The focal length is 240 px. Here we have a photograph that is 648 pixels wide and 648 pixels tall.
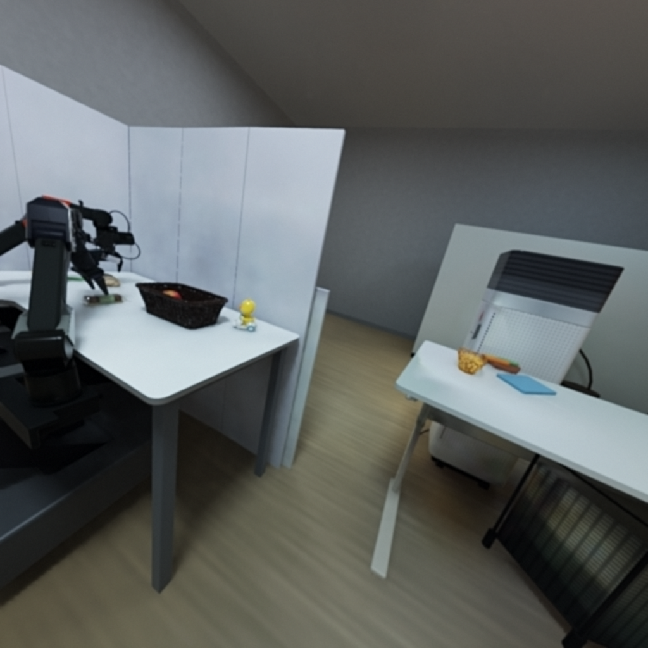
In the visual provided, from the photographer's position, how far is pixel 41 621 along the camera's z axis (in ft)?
2.148

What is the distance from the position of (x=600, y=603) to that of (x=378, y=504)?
73.4 centimetres

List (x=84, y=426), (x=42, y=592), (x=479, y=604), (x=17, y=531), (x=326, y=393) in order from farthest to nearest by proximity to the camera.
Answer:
(x=326, y=393) > (x=84, y=426) > (x=479, y=604) > (x=42, y=592) > (x=17, y=531)

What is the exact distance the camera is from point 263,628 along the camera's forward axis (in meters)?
0.724

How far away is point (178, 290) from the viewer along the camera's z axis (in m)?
1.029

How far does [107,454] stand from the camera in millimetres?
845

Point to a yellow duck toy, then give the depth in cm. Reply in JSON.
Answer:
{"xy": [249, 309], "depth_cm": 92.1}

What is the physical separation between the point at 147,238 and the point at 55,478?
112.1 cm

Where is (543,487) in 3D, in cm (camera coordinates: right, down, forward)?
(83.9, 62.6, 92.6)

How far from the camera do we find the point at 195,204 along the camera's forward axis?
1143 millimetres

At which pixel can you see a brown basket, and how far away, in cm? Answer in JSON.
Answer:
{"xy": [186, 313], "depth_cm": 81.6}

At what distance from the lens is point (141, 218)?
1.324m

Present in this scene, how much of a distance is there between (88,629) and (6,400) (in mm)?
676

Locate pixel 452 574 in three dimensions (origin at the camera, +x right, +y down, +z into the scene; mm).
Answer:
(507, 993, 957)

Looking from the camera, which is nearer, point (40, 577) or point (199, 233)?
point (40, 577)

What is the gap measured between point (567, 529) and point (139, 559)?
1.480m

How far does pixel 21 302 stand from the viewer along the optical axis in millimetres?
784

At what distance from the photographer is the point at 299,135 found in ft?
2.860

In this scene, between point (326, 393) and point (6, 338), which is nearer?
point (6, 338)
